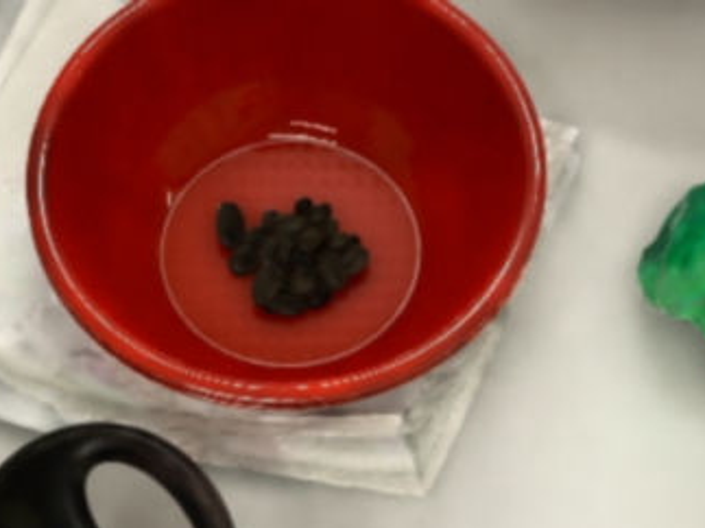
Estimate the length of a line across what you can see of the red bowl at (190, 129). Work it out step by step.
Physical span: about 16.0 cm
Edge pixels: (26, 201), (545, 201)
Apparent span = 545 - 26 = 519 px
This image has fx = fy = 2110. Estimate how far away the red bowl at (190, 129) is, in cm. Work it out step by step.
Depth = focal length * physical span / apparent span = 2110 * 16.0 / 519 = 65.0 cm
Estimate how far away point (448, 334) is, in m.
0.63
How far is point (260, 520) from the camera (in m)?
0.67
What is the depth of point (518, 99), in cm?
66.4
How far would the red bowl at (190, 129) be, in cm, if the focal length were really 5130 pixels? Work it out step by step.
Depth = focal length * physical span / apparent span = 5130 * 16.0 / 519 = 158.2 cm
